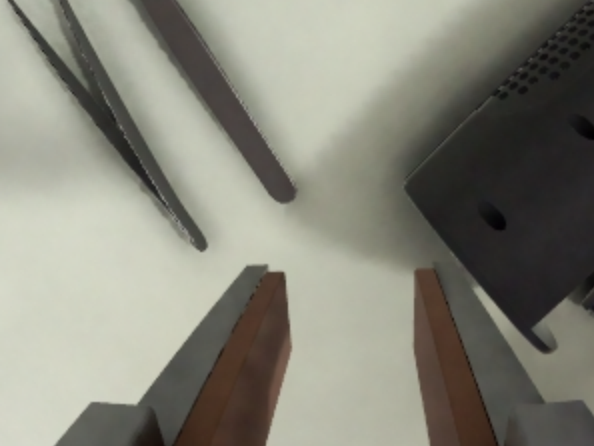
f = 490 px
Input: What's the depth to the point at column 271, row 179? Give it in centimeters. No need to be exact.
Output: 16 cm
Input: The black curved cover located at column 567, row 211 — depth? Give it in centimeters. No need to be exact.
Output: 11 cm
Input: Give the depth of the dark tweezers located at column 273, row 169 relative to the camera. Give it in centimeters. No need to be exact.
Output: 16 cm
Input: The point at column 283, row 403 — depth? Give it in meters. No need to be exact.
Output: 0.21 m
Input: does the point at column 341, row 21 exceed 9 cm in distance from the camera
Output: yes
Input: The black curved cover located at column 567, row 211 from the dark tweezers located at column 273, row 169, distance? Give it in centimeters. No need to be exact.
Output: 9 cm
